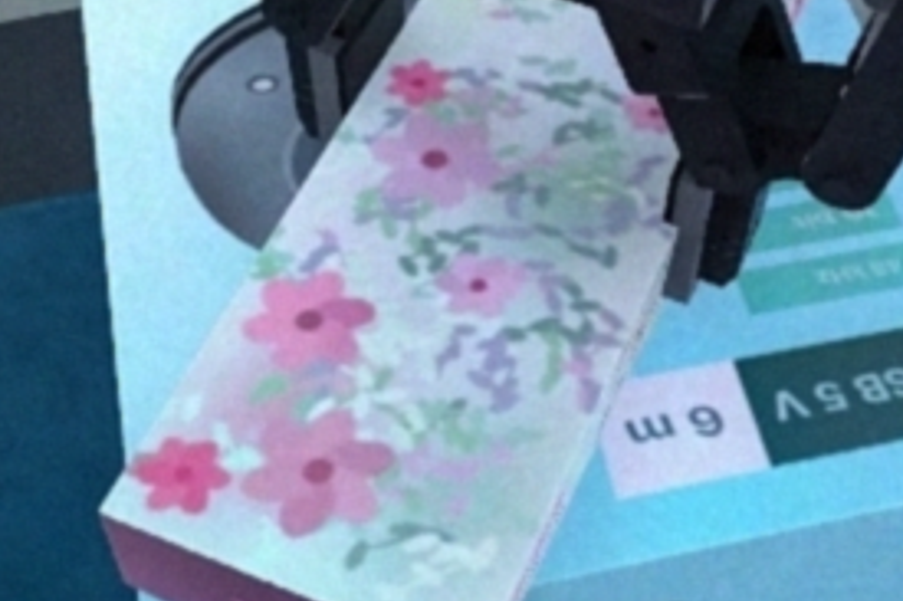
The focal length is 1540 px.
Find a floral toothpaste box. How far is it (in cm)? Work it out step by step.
Position in the image: (471, 247)
Edges: (263, 250), (609, 417)
Apparent size = √((609 - 263)² + (417 - 250)²) = 384 px
Physical size ≈ 6.1 cm
Distance = focal length × physical size / apparent size = 1540 × 6.1 / 384 = 24.5 cm
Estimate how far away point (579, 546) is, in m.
0.27
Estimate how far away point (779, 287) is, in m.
0.30
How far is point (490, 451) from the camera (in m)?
0.23
